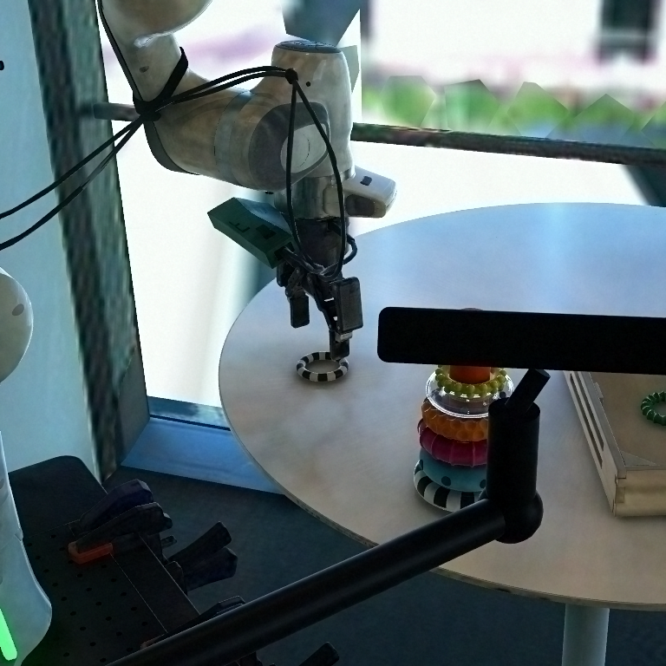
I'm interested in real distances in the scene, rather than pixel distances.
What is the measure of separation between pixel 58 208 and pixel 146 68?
0.163 metres

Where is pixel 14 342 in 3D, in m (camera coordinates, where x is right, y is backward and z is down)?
(-0.232, -0.950, 0.007)

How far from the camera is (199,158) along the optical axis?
4.284 ft

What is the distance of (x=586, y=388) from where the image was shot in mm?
1367

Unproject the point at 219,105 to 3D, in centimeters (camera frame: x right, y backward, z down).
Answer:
(-11.2, -128.8, -22.5)

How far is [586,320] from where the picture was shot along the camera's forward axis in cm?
68.0

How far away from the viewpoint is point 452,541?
2.290 feet

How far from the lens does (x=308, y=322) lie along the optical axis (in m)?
1.536

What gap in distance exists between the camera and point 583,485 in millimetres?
1304

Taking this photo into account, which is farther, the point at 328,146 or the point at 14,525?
the point at 328,146

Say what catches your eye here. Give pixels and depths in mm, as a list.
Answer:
- yellow-green ring (447, 383): 1222 mm
- green ring (645, 401): 1415 mm

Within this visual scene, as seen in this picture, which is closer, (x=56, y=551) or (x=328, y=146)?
(x=328, y=146)

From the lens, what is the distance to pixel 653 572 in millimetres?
1180

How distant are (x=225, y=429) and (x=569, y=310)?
186.1cm

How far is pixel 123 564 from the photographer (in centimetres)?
130.5

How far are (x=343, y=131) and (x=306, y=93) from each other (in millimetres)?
71

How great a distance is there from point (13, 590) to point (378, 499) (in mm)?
370

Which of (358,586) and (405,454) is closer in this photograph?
(358,586)
